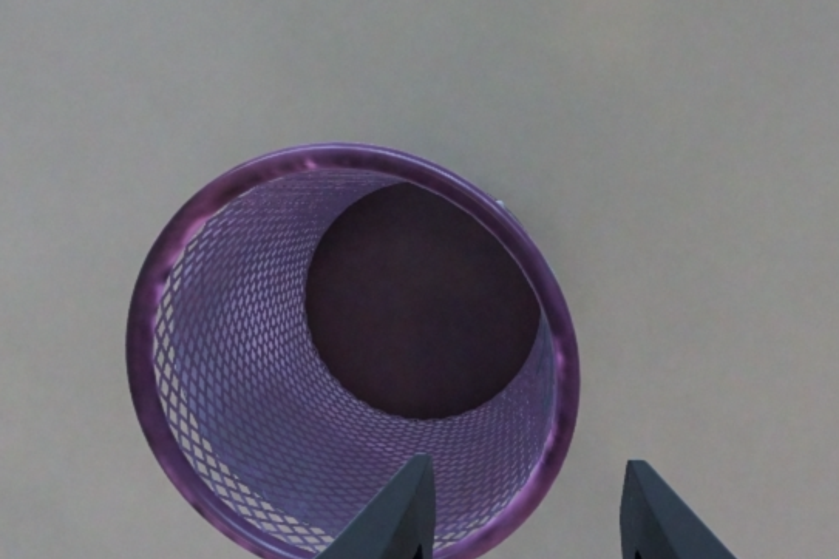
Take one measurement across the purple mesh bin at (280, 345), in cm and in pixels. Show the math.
Actual size ≈ 8.9 cm
Opposite edges: (125, 350), (580, 365)
Apparent size = √((580 - 125)² + (365 - 350)²) = 455 px
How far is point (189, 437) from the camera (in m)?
0.139
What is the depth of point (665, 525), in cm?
8.2
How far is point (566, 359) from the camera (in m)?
0.121
